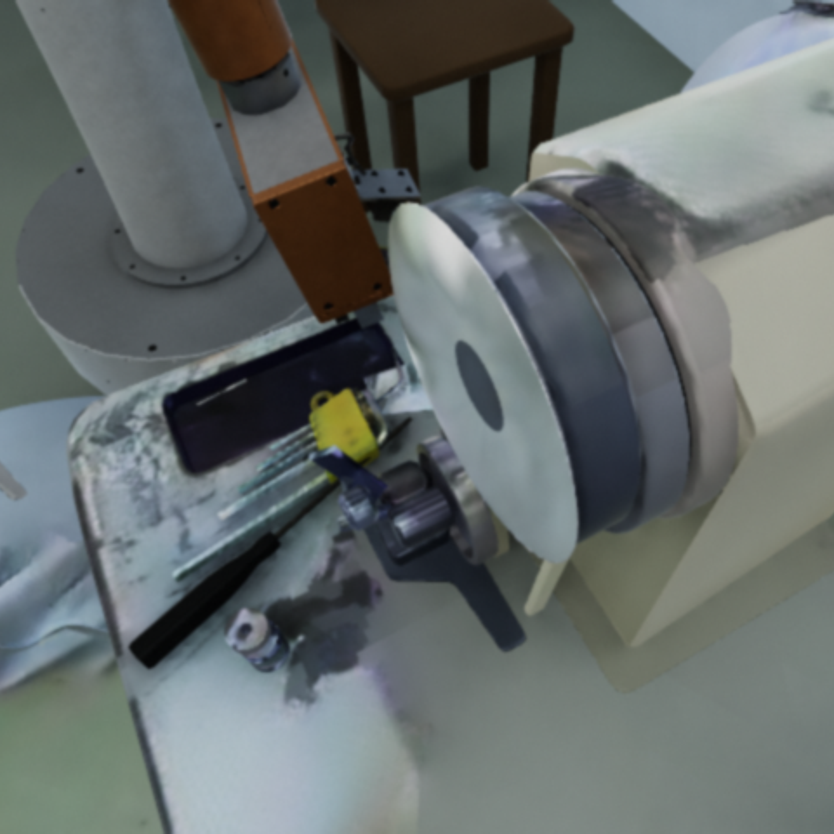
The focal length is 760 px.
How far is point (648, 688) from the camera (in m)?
0.409
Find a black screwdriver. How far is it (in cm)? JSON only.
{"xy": [185, 626], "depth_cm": 41.3}
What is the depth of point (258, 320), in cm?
113.0
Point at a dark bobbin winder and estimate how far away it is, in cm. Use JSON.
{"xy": [435, 541], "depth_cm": 44.0}
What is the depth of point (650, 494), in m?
0.239
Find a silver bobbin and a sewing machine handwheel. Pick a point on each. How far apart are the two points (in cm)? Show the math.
Silver bobbin: at (254, 642), depth ≈ 38.7 cm
Sewing machine handwheel: at (490, 330), depth ≈ 21.3 cm
Gap in the image plane ≈ 18.0 cm
Depth gap = 38.7 - 21.3 = 17.4 cm
Straight-line distance = √(gap in the image plane² + depth gap²) = √(18.0² + 17.4²) = 25.0 cm
